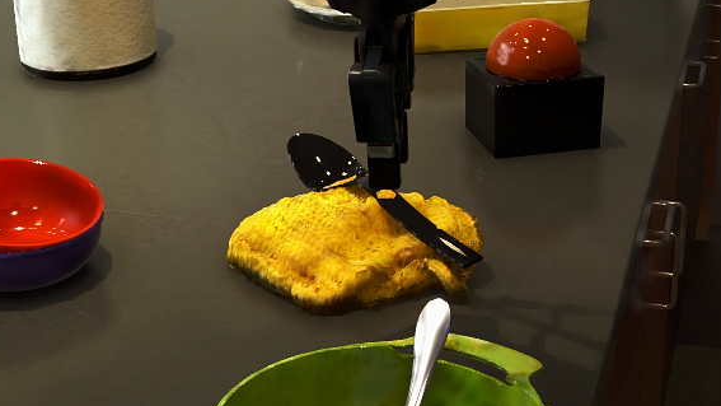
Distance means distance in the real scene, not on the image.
[request] how far the spot at column 595, row 348 from the spot at column 552, row 203
[reply] 257 millimeters
[request] Estimate the distance that separates the yellow cloth at column 328, row 239 and the black box at column 538, row 110.
[reply] 327 millimeters
[request] Identify the one closer to the camera: the white paper towel roll at column 109, row 0 or the purple bowl at column 56, row 267.
[reply] The purple bowl
[request] distance the white paper towel roll at column 109, row 0 and the purple bowl at column 56, row 267
[reply] 541 millimeters
[request] Tell me how far into the scene the black box at column 538, row 110 sits, measured from the camera.
[reply] 1340 millimeters
[request] Identify the one closer to the camera: the spot at column 552, row 203 or the spot at column 719, row 41.
[reply] The spot at column 552, row 203
[request] Less than 2500 millimeters from the camera: is that where the yellow cloth at column 328, row 239 is? Yes or no?
[reply] Yes
